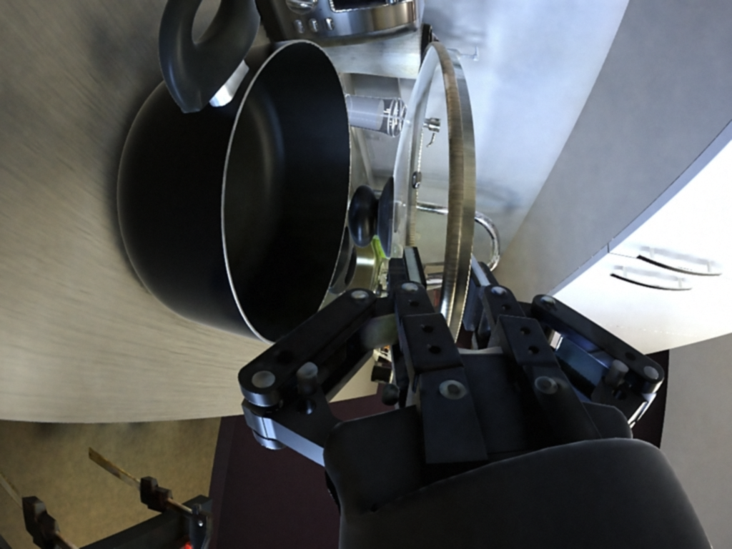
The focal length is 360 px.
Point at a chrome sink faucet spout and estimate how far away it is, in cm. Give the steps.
Pixel: (491, 229)
Edge pixels: (483, 214), (497, 265)
Span in pixels = √((497 − 483)² + (265 − 214)²) = 53 px
Real span ≈ 13.7 cm
Distance from the camera = focal length × real span / span in pixels = 360 × 13.7 / 53 = 93.1 cm
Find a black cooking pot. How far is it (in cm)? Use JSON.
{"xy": [236, 155], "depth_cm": 33.6}
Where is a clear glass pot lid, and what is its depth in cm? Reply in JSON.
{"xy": [439, 116], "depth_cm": 14.6}
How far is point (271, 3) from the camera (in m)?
0.29
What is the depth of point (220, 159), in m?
0.16
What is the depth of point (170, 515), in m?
0.37
